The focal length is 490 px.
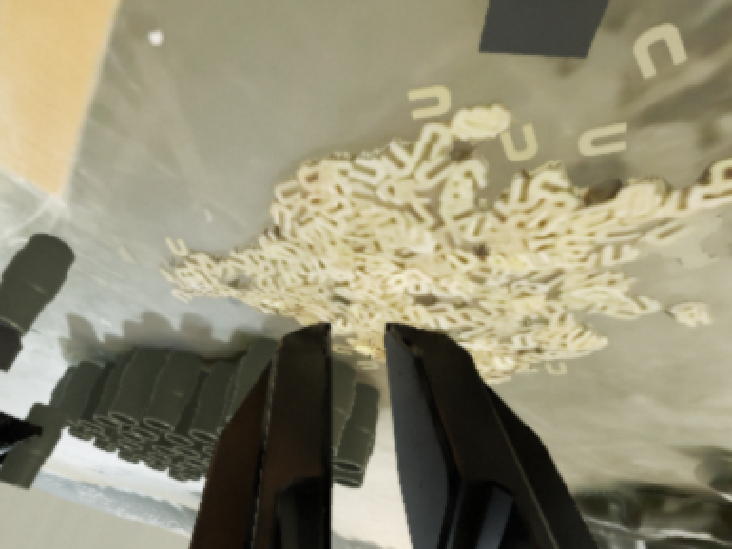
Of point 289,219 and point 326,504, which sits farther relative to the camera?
point 289,219

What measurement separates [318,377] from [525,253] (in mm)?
125

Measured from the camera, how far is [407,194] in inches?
6.54

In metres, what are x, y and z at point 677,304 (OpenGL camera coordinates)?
(0.109, -0.014, -0.194)

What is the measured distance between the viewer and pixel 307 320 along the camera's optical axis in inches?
9.55

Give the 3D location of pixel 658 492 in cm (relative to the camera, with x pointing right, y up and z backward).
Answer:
(18.9, -14.8, -33.7)

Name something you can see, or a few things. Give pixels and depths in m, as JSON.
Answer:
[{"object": "dark grey fitting", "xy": [35, 259], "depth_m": 0.220}]

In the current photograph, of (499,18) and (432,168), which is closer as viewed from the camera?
(499,18)

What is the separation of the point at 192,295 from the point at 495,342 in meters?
0.152

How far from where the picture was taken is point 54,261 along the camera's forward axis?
8.91 inches

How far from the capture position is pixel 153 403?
11.44 inches

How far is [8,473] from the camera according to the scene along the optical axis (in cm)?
25.2

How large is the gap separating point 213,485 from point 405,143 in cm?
12.4

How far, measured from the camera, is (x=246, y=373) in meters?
0.259

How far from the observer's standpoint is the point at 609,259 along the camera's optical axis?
17.8 cm

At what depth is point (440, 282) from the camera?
19.3cm

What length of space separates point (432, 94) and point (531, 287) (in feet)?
0.272

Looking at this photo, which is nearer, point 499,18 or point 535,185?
point 499,18
